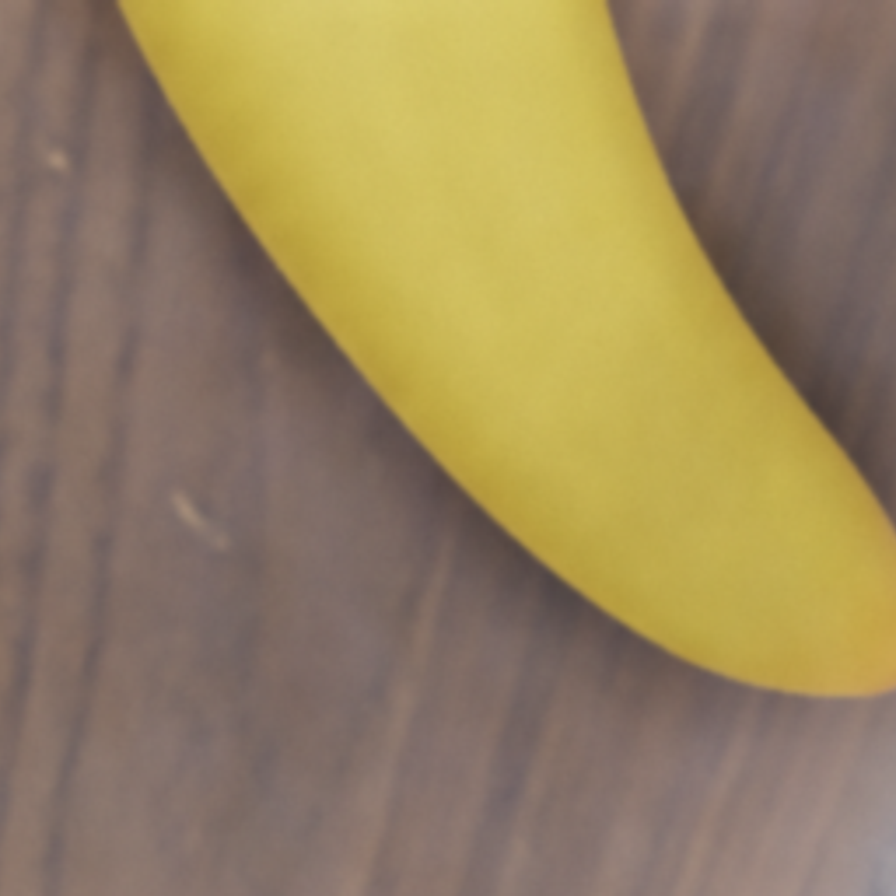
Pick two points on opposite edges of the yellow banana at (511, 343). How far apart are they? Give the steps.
True size ≈ 3.0 cm
Endpoints: (392, 410), (697, 241)
Apparent size = √((697 − 392)² + (410 − 241)²) = 349 px
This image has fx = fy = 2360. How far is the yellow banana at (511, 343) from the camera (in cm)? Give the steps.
Depth = focal length × true size / apparent size = 2360 × 3.0 / 349 = 20.3 cm
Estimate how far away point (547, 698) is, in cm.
26.9
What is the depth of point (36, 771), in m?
0.259
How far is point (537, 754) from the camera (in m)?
0.274
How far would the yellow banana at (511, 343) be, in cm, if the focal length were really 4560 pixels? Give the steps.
Depth = focal length × true size / apparent size = 4560 × 3.0 / 349 = 39.2 cm
